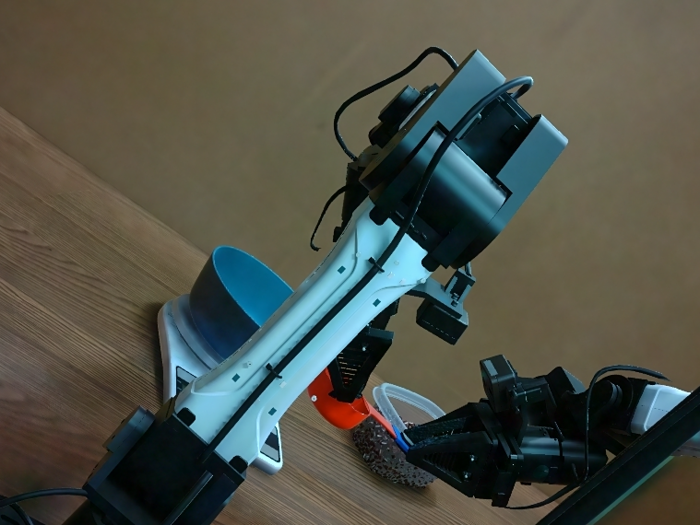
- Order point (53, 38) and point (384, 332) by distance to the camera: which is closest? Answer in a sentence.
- That's point (384, 332).
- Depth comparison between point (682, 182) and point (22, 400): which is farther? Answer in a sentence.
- Point (682, 182) is further.
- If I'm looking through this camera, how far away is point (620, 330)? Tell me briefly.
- 1.82 m, roughly.
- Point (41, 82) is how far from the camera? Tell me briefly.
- Roughly 1.49 m.
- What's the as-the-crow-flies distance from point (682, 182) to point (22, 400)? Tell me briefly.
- 1.01 m
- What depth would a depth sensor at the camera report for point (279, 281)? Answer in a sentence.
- The camera is 1.44 m from point (279, 281).
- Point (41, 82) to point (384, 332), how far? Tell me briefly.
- Just about 0.64 m.
